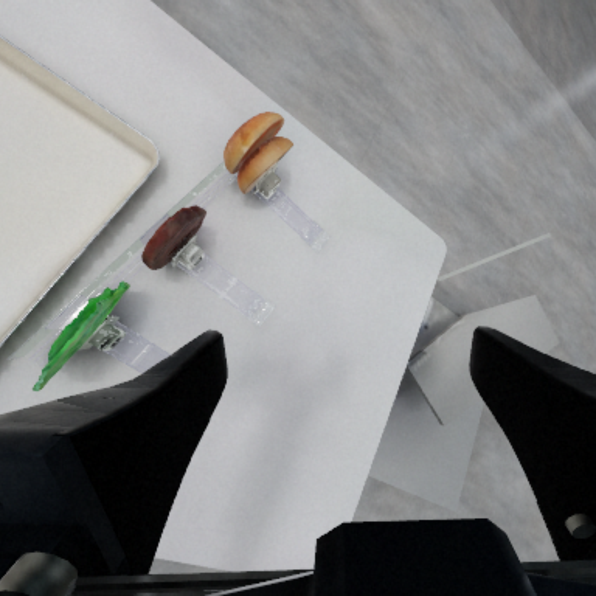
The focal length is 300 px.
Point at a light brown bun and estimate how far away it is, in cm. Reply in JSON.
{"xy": [250, 174], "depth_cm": 35.8}
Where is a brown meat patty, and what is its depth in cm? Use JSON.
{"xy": [160, 244], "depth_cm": 29.8}
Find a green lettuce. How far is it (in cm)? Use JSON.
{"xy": [95, 317], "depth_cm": 26.2}
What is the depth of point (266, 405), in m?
0.41
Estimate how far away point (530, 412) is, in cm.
8.8
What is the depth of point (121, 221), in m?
0.36
